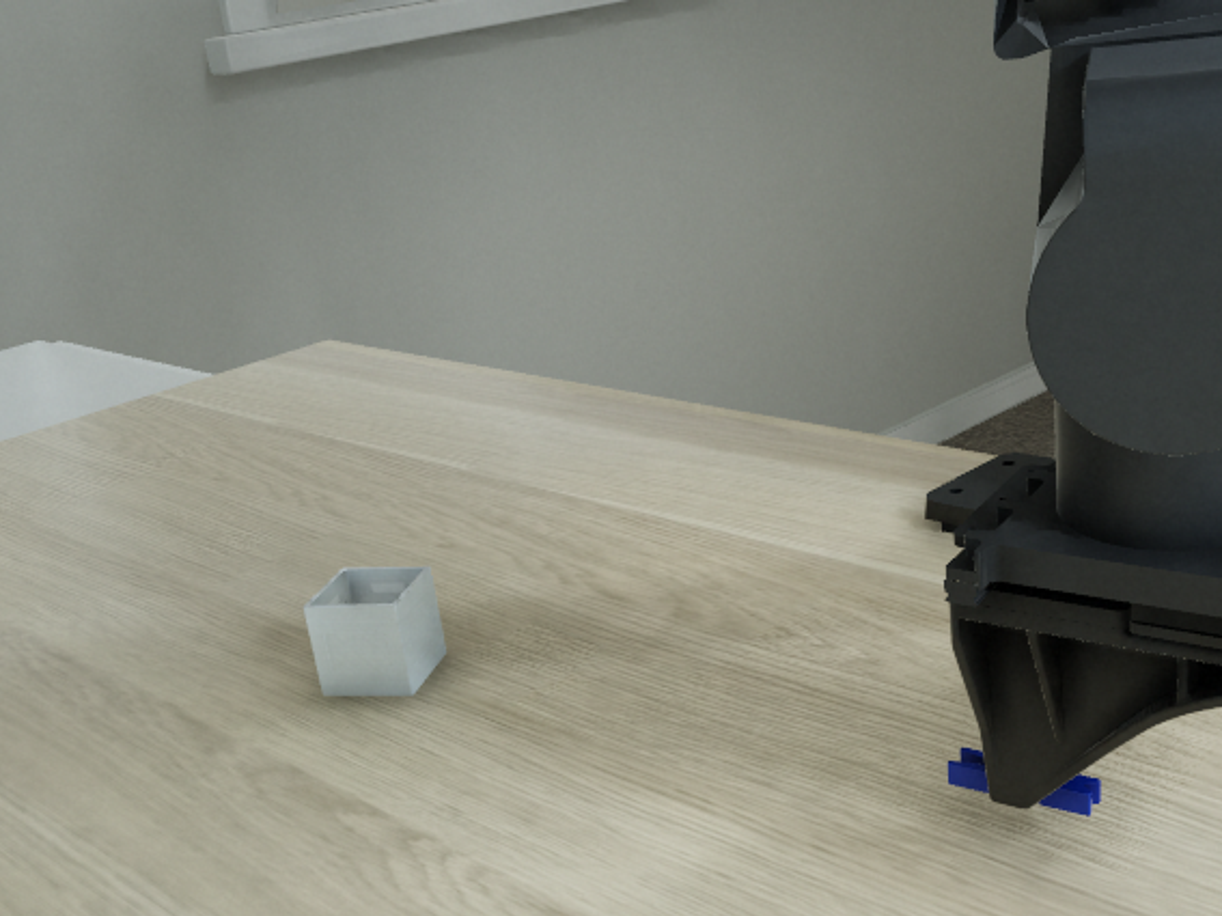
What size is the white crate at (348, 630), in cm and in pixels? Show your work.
Real span ≈ 5.4 cm
Edge pixels: (308, 631), (441, 631)
Apparent span = 441 - 308 = 133 px
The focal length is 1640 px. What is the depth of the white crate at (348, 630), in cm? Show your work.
Depth = focal length * real span / apparent span = 1640 * 5.4 / 133 = 66.6 cm
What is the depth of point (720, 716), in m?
0.59
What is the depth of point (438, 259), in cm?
221.3
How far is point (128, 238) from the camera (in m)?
1.91
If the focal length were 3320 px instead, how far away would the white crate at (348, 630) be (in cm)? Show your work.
Depth = focal length * real span / apparent span = 3320 * 5.4 / 133 = 134.8 cm
